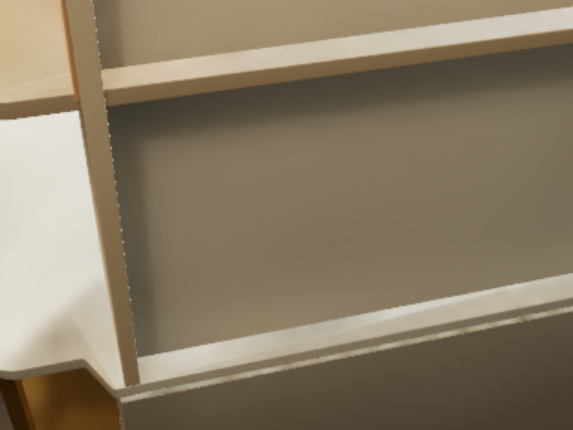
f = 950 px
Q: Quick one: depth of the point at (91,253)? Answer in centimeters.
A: ~68.5cm
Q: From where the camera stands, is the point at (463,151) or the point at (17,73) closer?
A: the point at (17,73)
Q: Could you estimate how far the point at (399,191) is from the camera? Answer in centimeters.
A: ~56.6cm
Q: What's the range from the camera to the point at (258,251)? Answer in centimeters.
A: ~57.6cm
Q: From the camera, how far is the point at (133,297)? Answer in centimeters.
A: ~57.9cm
